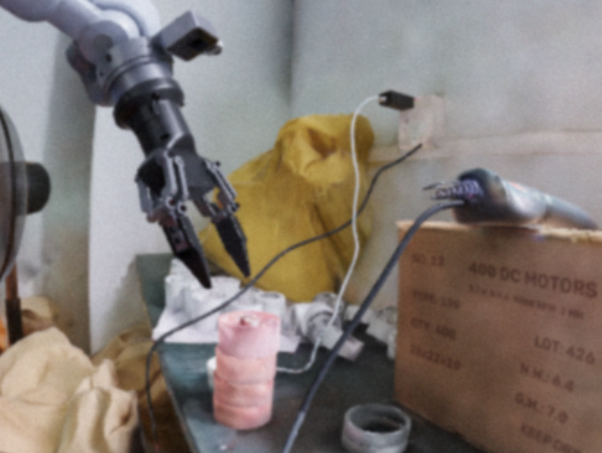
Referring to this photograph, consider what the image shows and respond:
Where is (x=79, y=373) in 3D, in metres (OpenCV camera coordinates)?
(-0.409, 0.264, 0.636)

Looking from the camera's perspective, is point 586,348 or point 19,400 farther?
point 19,400

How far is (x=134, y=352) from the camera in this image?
75.6 cm

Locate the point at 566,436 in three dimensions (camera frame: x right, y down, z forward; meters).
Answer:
(0.196, 0.137, 0.220)

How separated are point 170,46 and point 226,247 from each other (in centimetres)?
20.0

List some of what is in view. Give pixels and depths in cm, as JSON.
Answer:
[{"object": "electric screwdriver", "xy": [479, 204], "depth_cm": 24.8}]

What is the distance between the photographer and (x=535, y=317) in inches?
10.14

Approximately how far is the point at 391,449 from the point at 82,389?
0.493 metres

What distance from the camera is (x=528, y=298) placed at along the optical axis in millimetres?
264

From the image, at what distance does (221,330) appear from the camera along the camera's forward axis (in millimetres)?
329

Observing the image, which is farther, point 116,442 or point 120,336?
point 120,336

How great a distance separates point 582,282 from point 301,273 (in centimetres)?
56.9

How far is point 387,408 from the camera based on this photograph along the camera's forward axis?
329 mm

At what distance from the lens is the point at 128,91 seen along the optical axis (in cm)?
33.6

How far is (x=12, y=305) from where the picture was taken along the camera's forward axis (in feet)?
3.094

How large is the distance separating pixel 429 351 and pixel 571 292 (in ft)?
0.511

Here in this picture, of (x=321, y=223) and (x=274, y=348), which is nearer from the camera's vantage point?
(x=274, y=348)

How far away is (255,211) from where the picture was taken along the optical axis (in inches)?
29.24
